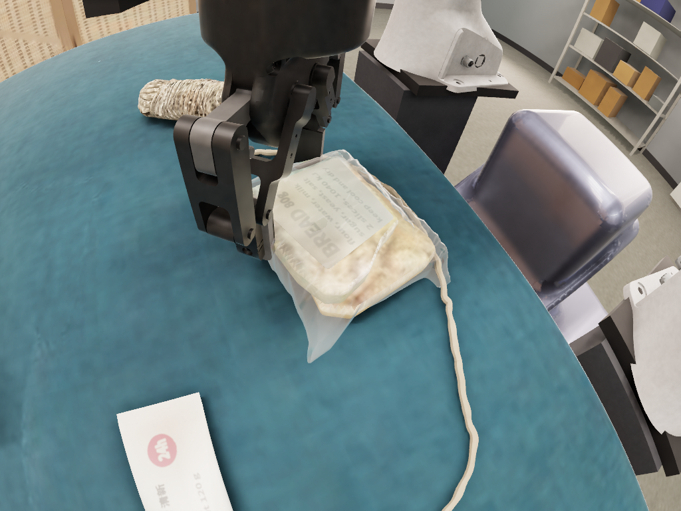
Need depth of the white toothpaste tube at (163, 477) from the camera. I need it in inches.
4.6 inches
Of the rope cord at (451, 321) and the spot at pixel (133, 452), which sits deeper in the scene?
the rope cord at (451, 321)
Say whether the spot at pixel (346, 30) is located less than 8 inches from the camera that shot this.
yes
